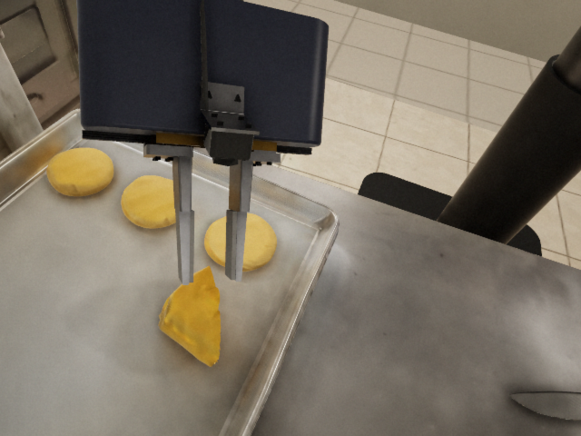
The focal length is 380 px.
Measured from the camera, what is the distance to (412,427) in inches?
15.16

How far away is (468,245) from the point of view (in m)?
0.541

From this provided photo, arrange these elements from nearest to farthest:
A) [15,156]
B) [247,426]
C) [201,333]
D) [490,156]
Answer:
1. [247,426]
2. [201,333]
3. [15,156]
4. [490,156]

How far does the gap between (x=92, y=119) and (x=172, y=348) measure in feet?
0.777

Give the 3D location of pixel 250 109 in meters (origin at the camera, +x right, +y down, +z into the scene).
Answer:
(-0.026, -0.069, 0.246)

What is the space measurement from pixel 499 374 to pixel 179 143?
1.382 feet

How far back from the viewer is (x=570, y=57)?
60.6cm

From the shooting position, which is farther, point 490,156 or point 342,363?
point 490,156

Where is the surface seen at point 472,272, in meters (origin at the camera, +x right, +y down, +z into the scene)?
(0.241, 0.072, 0.514)

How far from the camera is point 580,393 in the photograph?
1.375 ft

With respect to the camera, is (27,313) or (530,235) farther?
(530,235)

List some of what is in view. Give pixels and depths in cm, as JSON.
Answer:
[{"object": "knife", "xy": [565, 405], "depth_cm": 40.9}, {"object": "yellow dough disc", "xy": [70, 169], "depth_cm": 46.9}]

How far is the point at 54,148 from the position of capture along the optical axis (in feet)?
1.598

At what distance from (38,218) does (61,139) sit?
0.117 m

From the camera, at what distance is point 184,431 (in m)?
0.327

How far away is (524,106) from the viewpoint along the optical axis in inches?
27.07

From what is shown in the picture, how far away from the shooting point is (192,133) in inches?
9.21

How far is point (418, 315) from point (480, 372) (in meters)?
0.087
